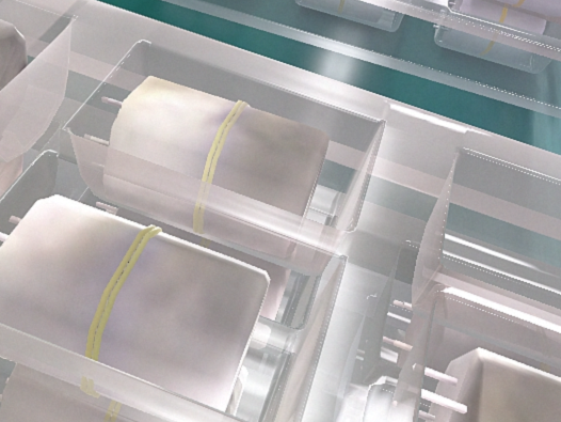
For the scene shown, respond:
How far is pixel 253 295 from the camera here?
0.13m

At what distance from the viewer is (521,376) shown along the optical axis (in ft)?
0.42

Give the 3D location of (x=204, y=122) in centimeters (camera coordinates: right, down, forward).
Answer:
(-2.0, -2.3, 16.0)

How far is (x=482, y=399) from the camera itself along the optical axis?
12.4cm

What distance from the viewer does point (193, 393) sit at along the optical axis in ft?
0.41

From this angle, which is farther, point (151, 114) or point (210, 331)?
point (151, 114)

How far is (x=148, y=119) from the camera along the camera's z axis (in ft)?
0.52

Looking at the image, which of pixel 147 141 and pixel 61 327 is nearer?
pixel 61 327

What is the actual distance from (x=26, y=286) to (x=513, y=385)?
102mm

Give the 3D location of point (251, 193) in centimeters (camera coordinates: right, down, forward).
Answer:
(-0.8, -0.4, 15.8)

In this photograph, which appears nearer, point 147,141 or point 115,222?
point 115,222

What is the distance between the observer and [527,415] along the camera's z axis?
12.3cm

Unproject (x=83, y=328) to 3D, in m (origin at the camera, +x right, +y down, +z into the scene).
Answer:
(-0.040, 0.024, 0.121)

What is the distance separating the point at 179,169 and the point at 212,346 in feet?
0.18

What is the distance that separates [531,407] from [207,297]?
69mm

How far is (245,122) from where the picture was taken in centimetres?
16.4

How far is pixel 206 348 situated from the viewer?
0.12 meters

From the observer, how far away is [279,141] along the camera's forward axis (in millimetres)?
160

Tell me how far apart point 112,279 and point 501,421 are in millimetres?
82

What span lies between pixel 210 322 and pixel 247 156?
0.05m
